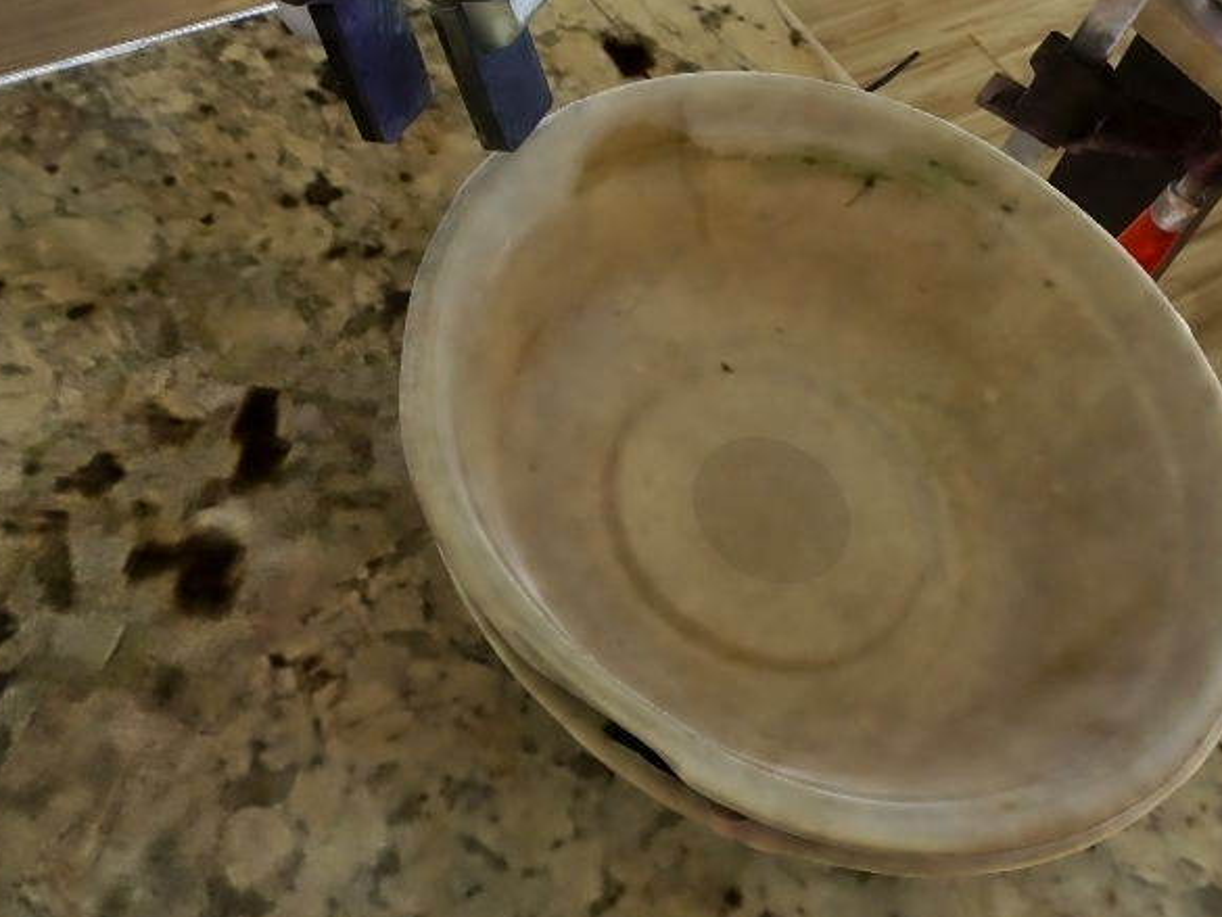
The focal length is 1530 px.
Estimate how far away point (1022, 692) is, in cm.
36.4
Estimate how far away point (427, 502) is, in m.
0.312
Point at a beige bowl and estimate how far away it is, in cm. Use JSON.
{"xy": [851, 322], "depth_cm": 43.4}
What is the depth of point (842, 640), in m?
0.378
